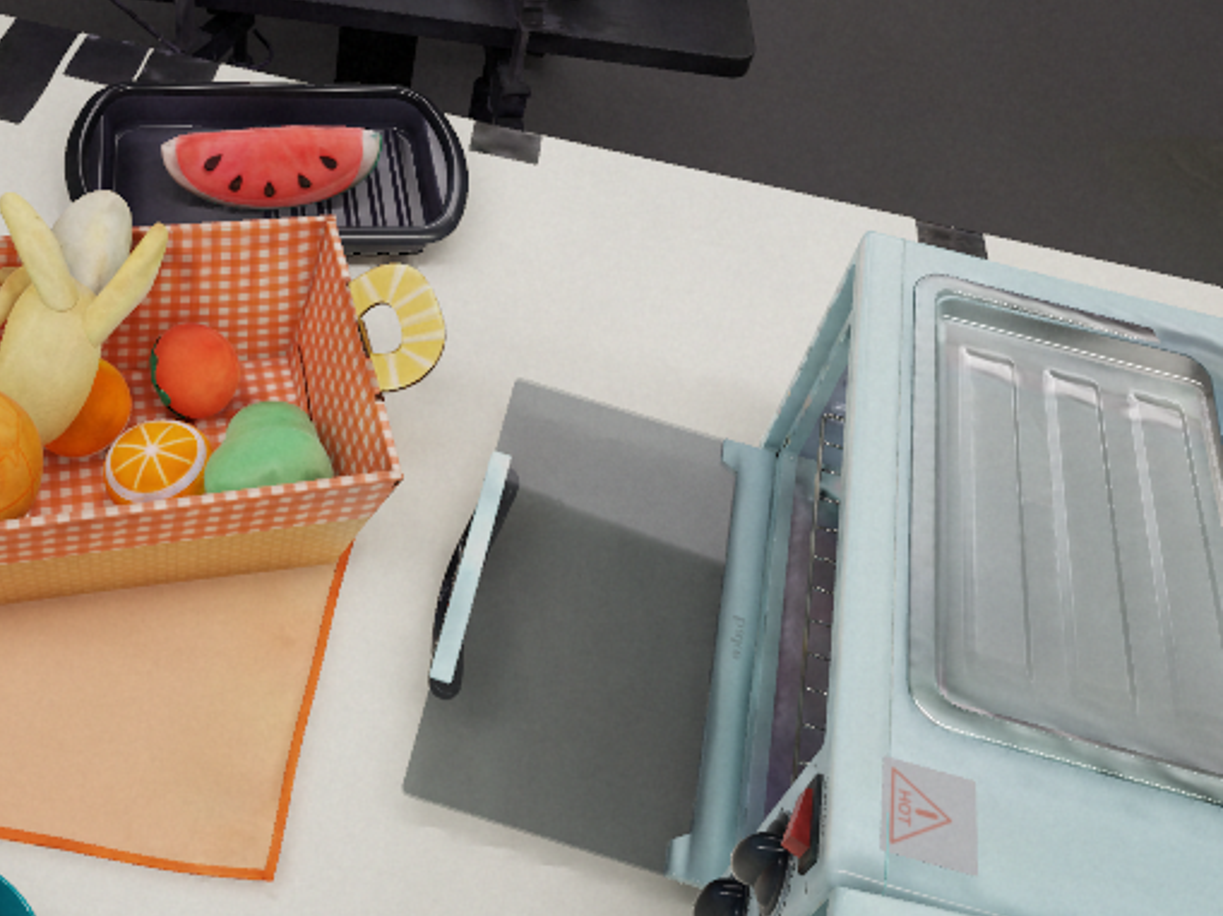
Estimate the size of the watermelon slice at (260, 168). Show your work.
Actual size ≈ 12.9 cm
Opposite edges: (170, 175), (377, 161)
Apparent size = √((377 − 170)² + (175 − 161)²) = 207 px
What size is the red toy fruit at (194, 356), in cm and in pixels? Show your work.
Actual size ≈ 5.2 cm
Opposite edges: (194, 322), (194, 417)
Apparent size = 417 − 322 = 95 px
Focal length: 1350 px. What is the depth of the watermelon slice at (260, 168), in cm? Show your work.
Distance from the camera = focal length × actual size ÷ apparent size = 1350 × 12.9 ÷ 207 = 84.1 cm
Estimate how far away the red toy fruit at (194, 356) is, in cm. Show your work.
Distance from the camera = focal length × actual size ÷ apparent size = 1350 × 5.2 ÷ 95 = 73.9 cm
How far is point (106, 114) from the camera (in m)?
0.884
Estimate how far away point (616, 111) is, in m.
2.266
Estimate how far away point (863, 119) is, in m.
2.346
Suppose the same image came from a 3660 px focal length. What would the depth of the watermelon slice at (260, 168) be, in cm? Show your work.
Distance from the camera = focal length × actual size ÷ apparent size = 3660 × 12.9 ÷ 207 = 228.1 cm
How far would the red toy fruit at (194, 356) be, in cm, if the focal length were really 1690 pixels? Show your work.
Distance from the camera = focal length × actual size ÷ apparent size = 1690 × 5.2 ÷ 95 = 92.5 cm
